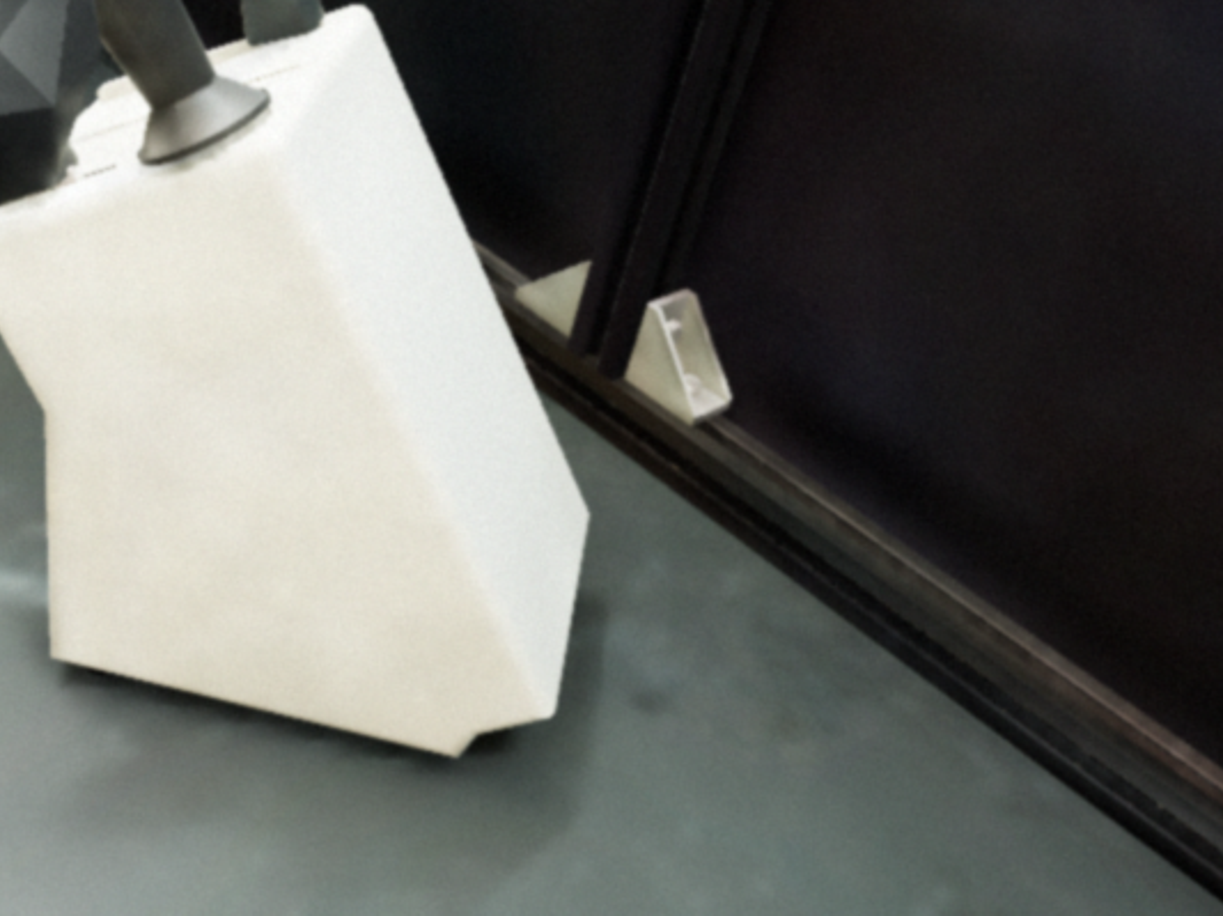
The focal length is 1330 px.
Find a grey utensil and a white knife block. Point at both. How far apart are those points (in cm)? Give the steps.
Grey utensil: at (189, 120), depth ~ 21.4 cm
White knife block: at (221, 542), depth ~ 26.0 cm
Difference in the image plane ~ 7.2 cm
Depth difference = 26.0 - 21.4 = 4.6 cm
Total distance = sqrt(difference in the image plane**2 + depth difference**2) = sqrt(7.2**2 + 4.6**2) = 8.5 cm
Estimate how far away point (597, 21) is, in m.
0.394
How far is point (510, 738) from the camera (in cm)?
30.8
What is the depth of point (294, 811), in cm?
27.6
